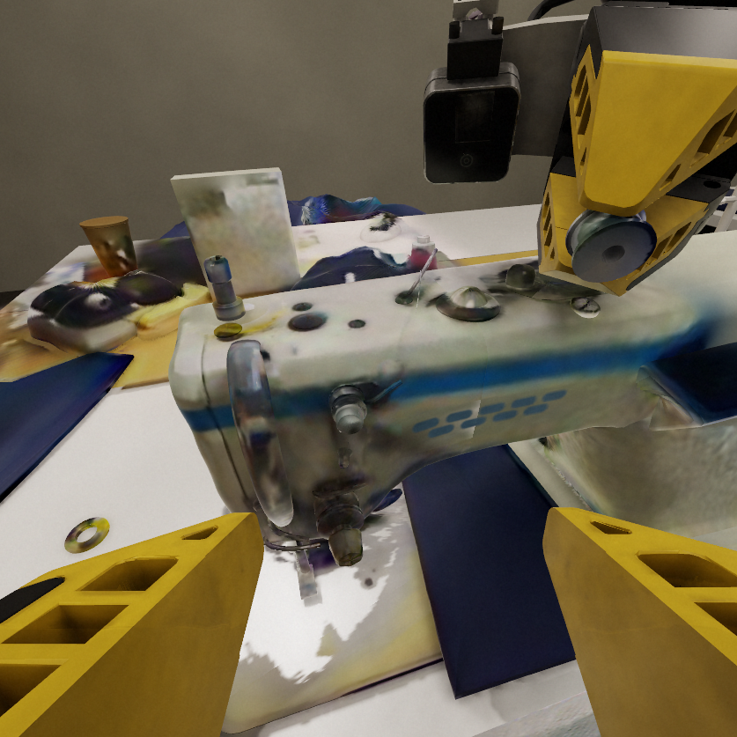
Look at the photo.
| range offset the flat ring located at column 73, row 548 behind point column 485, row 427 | 14.0 cm |
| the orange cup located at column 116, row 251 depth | 87.6 cm |
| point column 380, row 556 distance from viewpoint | 33.3 cm |
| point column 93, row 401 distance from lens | 53.6 cm |
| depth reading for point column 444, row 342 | 18.1 cm |
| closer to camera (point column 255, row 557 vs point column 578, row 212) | Point column 255, row 557 |
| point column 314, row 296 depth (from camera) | 22.2 cm |
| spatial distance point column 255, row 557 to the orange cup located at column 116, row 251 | 99.7 cm |
